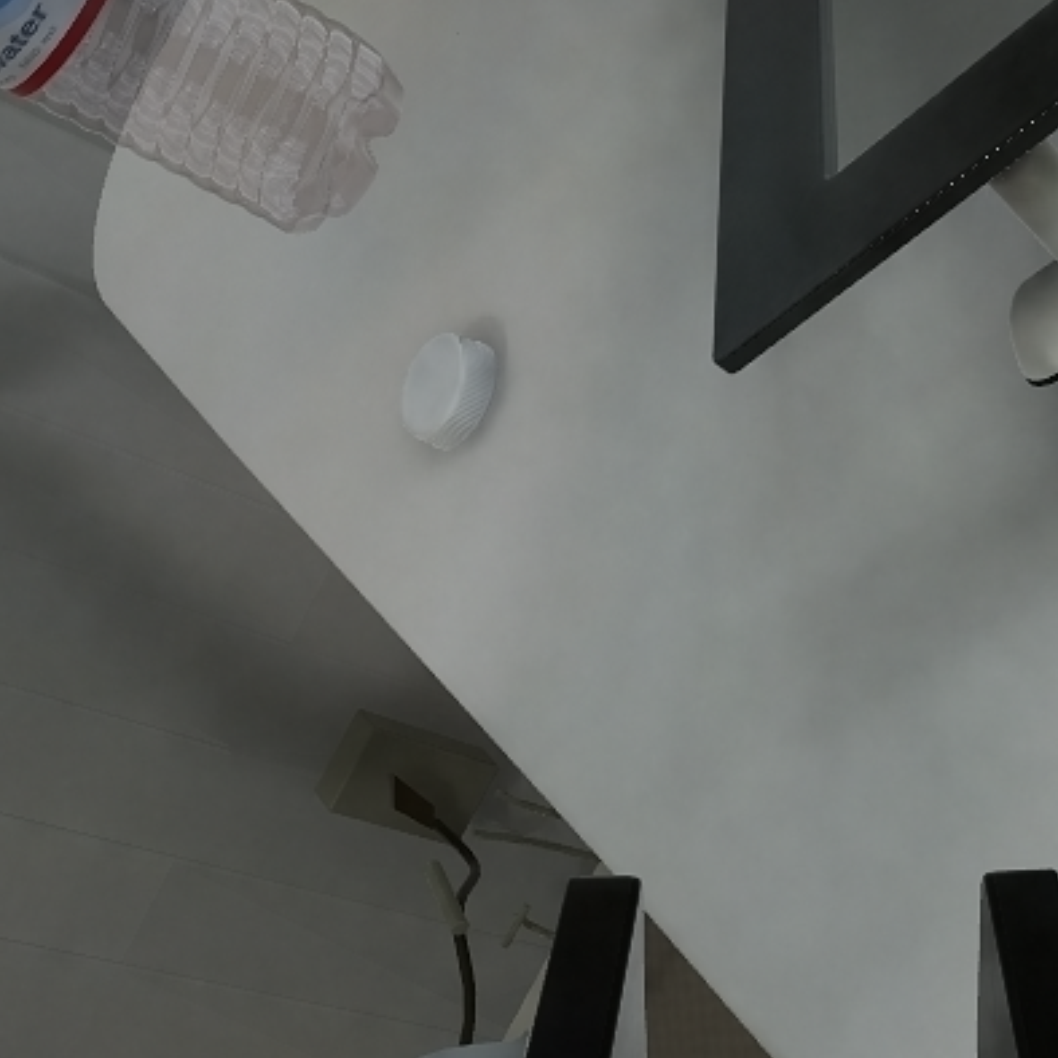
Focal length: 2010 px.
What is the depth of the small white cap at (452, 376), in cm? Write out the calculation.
Actual size ≈ 2.8 cm
Endpoints: (431, 442), (465, 338)
Apparent size = √((465 − 431)² + (442 − 338)²) = 109 px
Depth = focal length × actual size / apparent size = 2010 × 2.8 / 109 = 51.6 cm
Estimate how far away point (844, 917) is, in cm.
35.6
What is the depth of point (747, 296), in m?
0.343
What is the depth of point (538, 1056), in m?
0.159
